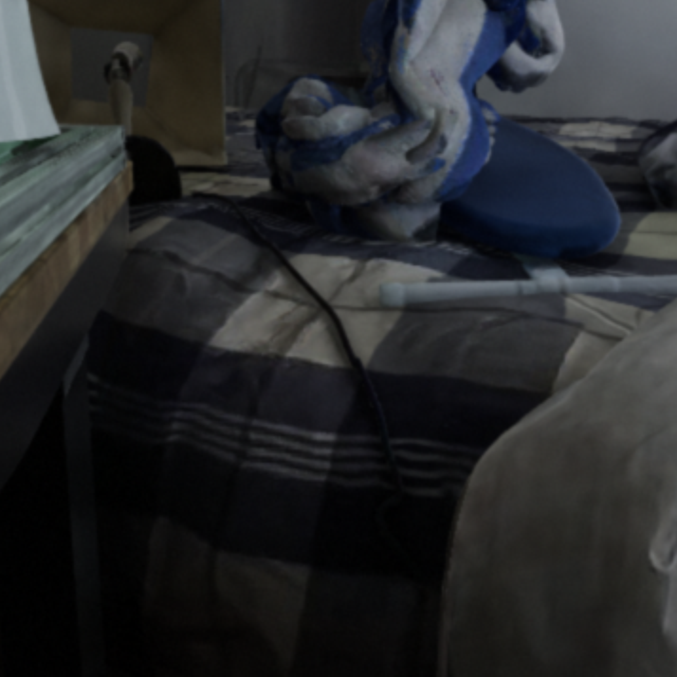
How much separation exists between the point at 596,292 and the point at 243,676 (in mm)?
422

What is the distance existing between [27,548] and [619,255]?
0.592 meters

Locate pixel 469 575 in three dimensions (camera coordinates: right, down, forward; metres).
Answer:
(0.073, 0.130, 0.485)

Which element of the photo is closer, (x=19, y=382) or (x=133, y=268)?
(x=19, y=382)

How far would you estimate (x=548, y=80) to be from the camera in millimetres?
2070

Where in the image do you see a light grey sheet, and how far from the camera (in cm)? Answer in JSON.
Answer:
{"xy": [630, 548], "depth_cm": 42.2}

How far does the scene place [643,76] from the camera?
6.481ft

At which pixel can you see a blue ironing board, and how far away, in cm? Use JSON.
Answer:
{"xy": [573, 211], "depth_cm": 85.6}

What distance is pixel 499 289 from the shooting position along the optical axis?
742 millimetres

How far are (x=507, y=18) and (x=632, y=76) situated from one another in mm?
1269

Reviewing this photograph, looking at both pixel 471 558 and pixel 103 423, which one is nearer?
pixel 471 558

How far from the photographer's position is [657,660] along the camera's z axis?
0.435 m

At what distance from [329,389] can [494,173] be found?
0.499m

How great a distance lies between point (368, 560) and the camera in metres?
0.632

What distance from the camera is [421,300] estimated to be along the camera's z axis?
74.1 centimetres

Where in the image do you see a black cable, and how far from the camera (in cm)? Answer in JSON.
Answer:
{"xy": [366, 382], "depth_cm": 66.8}

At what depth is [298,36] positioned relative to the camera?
2706 mm

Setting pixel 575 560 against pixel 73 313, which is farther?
pixel 73 313

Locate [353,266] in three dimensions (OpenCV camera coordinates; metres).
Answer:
(0.015, -0.067, 0.802)

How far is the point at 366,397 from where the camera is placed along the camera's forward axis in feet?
2.197
